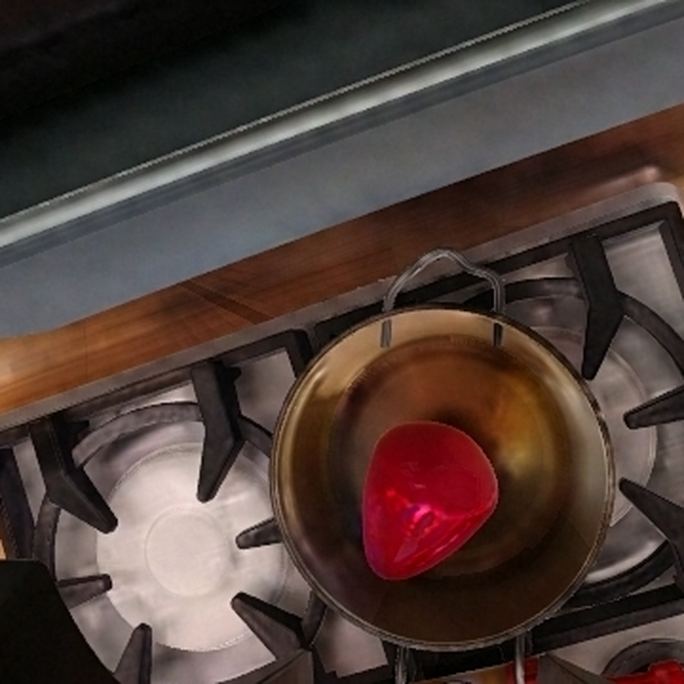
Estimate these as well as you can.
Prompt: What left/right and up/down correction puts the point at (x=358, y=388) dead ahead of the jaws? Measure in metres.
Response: 0.023 to the left, 0.025 up

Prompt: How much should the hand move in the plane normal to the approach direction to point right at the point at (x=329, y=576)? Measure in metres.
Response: 0.029 to the left, 0.014 down

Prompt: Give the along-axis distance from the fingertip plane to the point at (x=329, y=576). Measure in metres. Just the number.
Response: 0.043

